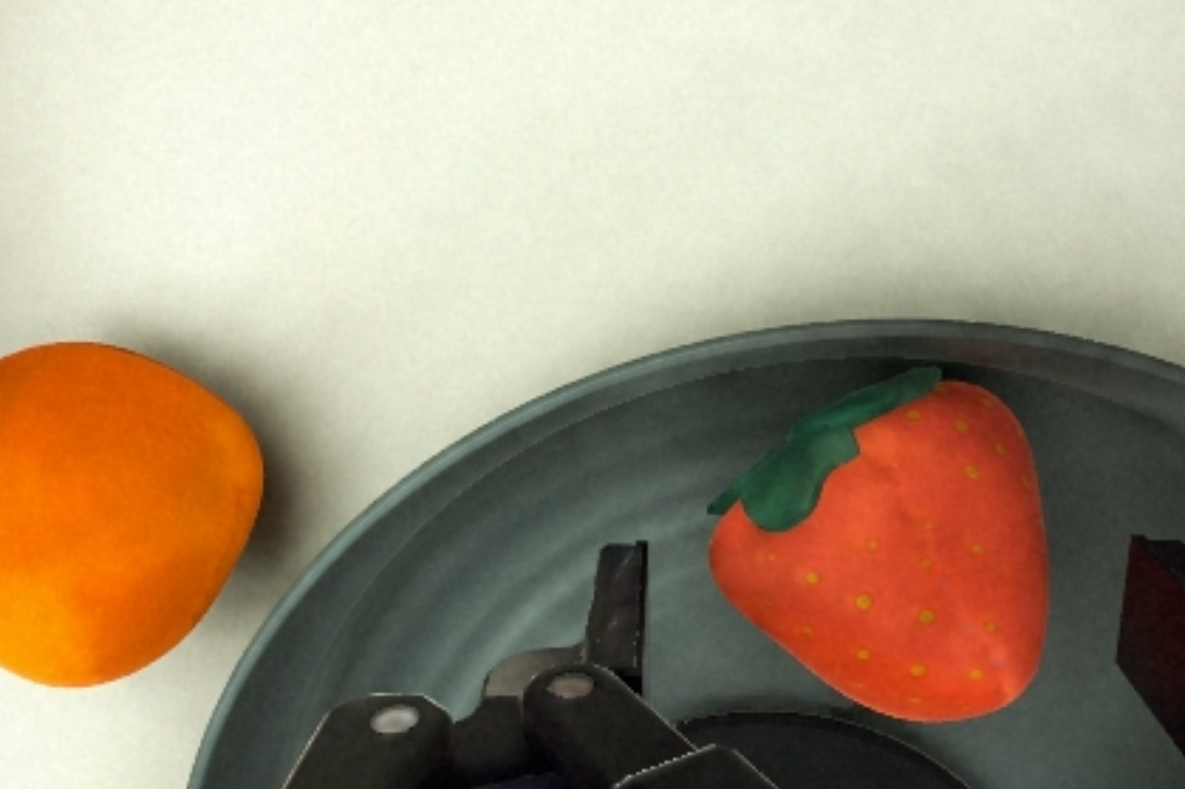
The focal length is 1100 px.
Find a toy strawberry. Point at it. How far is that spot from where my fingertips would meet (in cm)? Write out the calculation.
Where the fingertips would meet: pixel (874, 573), depth ~ 17.2 cm
Toy strawberry: pixel (866, 578), depth ~ 15.2 cm
Forward = object depth - fingertip depth = 15.2 - 17.2 = -2.0 cm
Right of the fingertips ~ -0.5 cm
Down from the fingertips ~ -0.2 cm
Straight-line distance = sqrt(forward**2 + right**2 + down**2) = sqrt((-2.0)**2 + (-0.5)**2 + (-0.2)**2) = 2.1 cm
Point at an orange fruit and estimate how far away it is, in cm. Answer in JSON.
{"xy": [55, 513], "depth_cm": 16.6}
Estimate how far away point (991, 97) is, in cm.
18.5
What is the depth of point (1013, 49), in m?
0.183
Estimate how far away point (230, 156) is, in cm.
19.3
